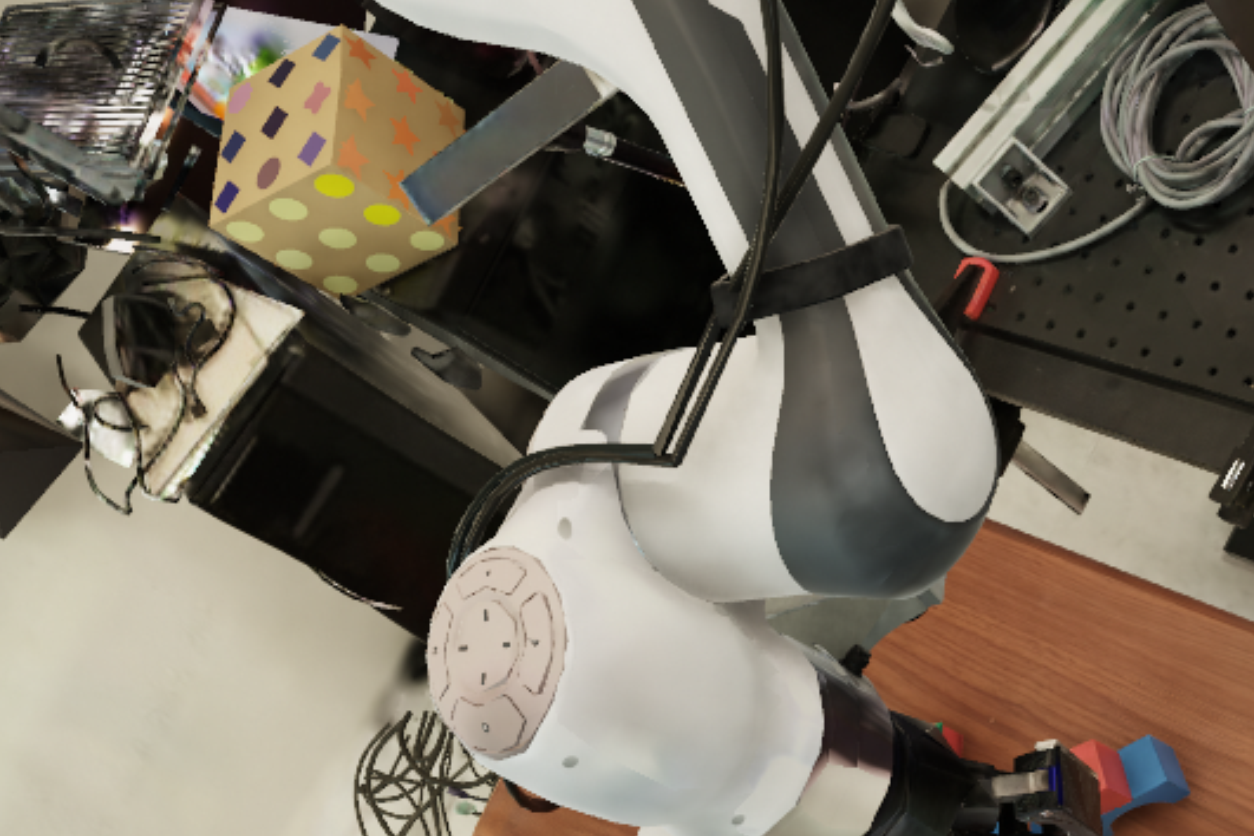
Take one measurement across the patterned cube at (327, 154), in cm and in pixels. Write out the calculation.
Physical size ≈ 29.9 cm
Opposite edges: (227, 98), (460, 229)
Size in the image = sqrt((460 - 227)^2 + (229 - 98)^2) = 267 px
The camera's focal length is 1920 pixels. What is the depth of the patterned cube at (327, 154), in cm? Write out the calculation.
Depth = focal length * physical size / size in the image = 1920 * 29.9 / 267 = 215.0 cm
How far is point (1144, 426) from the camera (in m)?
1.17
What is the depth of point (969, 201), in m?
1.31
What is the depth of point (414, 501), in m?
2.25
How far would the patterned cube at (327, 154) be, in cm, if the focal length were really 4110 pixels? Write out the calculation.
Depth = focal length * physical size / size in the image = 4110 * 29.9 / 267 = 460.3 cm
